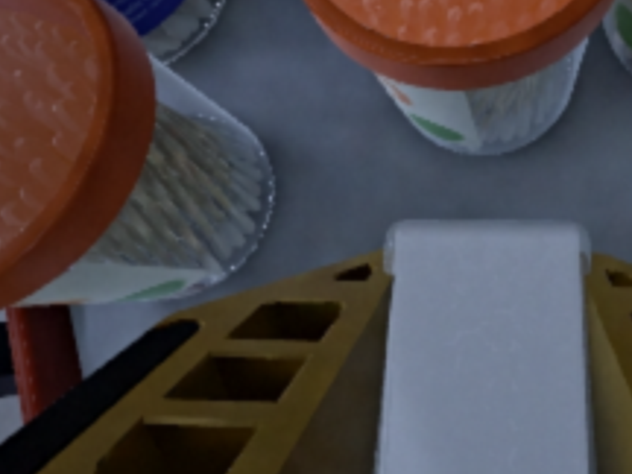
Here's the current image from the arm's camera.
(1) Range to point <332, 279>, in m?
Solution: Approximately 0.086 meters.
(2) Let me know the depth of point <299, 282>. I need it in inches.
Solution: Approximately 3.4 inches.
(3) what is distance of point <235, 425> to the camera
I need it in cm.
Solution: Approximately 5.9 centimeters.
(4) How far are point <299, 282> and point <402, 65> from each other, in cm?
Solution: Approximately 3.9 centimeters.
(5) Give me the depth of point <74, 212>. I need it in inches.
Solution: Approximately 4.3 inches.
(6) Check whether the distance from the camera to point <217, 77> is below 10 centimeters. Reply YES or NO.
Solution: NO.
